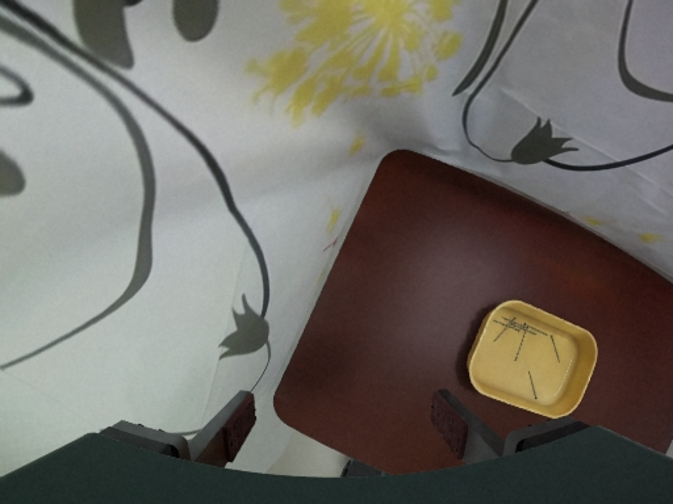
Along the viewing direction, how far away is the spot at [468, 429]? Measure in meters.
0.092 meters
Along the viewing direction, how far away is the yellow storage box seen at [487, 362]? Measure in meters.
0.469 meters
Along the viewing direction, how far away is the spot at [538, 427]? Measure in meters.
0.065 meters
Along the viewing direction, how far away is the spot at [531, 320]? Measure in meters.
0.464 meters
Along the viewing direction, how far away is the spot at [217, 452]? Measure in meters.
0.085 meters
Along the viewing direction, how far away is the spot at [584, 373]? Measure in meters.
0.385 meters
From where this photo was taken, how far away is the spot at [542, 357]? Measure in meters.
0.447 meters
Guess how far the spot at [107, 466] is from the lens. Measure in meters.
0.040 meters
